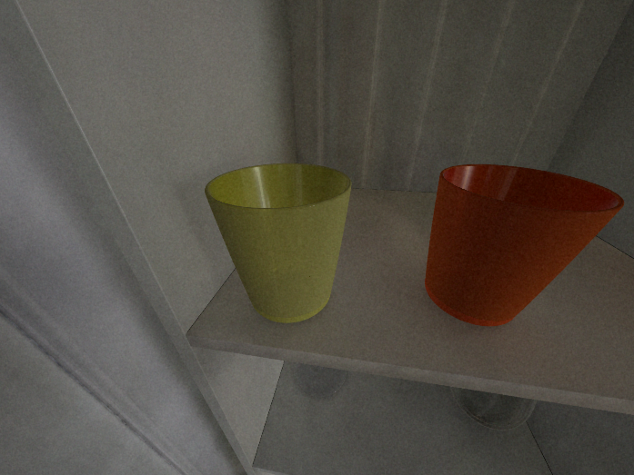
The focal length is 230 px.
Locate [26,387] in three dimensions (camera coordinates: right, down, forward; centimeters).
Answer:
(-26.2, 13.6, 21.1)

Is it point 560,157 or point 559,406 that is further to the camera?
point 560,157

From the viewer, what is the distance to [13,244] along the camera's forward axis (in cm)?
19.0

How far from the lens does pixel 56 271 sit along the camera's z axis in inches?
8.59

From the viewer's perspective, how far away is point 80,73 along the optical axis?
0.083m

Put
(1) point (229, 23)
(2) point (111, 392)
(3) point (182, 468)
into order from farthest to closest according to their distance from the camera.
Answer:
1. (3) point (182, 468)
2. (2) point (111, 392)
3. (1) point (229, 23)

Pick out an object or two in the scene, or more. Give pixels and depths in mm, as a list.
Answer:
- yellow plastic cup (279,272): 115 mm
- orange plastic cup (506,246): 106 mm

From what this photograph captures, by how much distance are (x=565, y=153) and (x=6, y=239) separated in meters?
0.567

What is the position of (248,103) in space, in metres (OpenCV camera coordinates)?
(-0.057, -0.113, 0.200)

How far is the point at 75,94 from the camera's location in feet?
0.267

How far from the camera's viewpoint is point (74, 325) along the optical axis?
23.3 cm

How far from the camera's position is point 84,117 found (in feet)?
0.277

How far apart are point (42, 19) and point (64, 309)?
0.258 metres

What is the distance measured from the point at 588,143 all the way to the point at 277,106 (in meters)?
0.349

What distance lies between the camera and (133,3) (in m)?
0.099

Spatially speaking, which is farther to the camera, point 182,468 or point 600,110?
point 182,468

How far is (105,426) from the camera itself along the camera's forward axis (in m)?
0.282

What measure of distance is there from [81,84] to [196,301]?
11.6 cm
